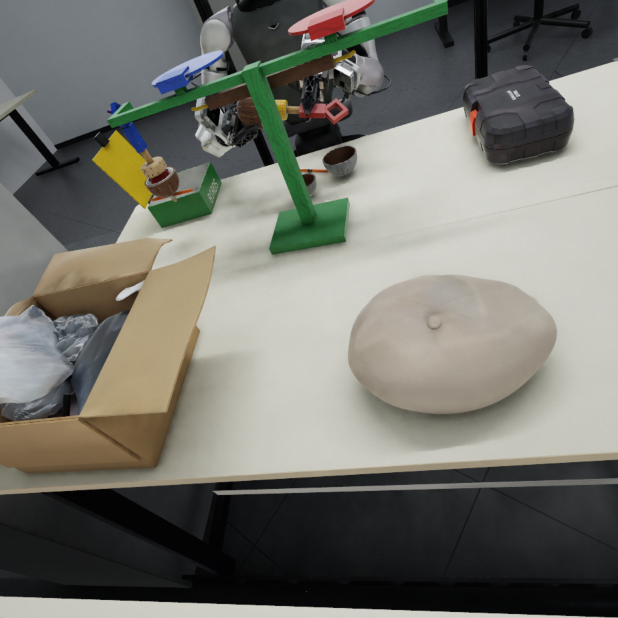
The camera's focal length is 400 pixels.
### Estimate the distance between the camera and the stand @ (304, 231).
Options: 785 mm | 361 mm
785 mm

### Judging by depth only, is the crumpled plastic film @ (81, 330) nearer to the viewer than the dark grey case @ (499, 110)?
Options: No | Yes
Yes

### Say the depth of the red-handled rod @ (324, 110).
Options: 1267 mm | 768 mm
768 mm

